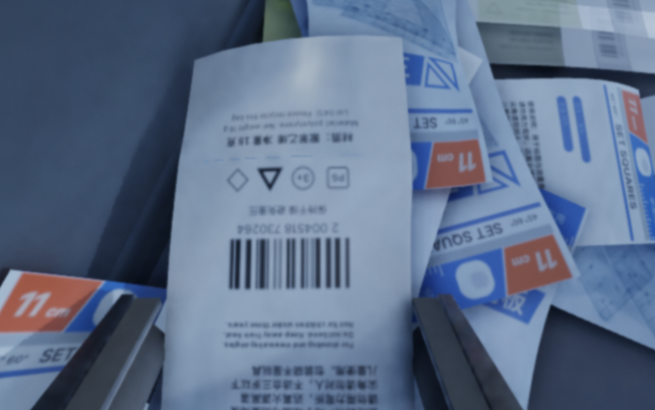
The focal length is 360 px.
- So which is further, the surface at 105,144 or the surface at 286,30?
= surface at 286,30
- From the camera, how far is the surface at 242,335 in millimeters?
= 107
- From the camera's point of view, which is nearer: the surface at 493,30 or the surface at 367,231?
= surface at 367,231
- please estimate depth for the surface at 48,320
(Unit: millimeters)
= 102
